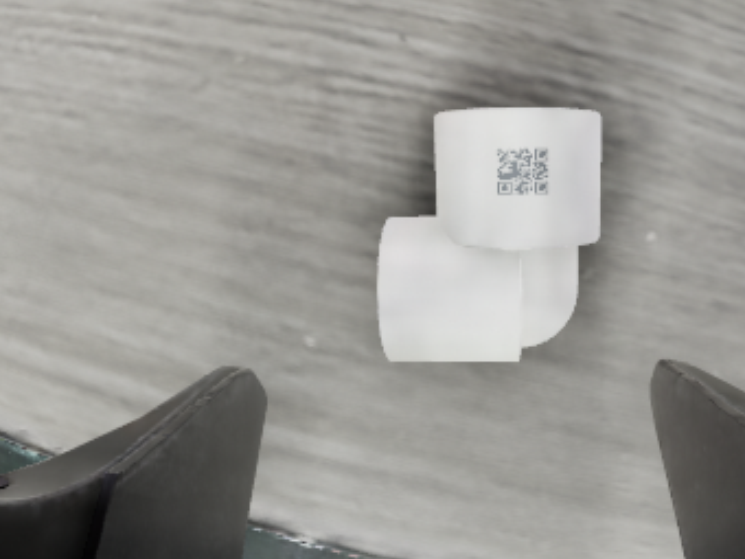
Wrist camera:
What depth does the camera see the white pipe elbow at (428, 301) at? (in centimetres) around 15.3 cm
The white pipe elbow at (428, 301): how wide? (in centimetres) around 4.8 cm
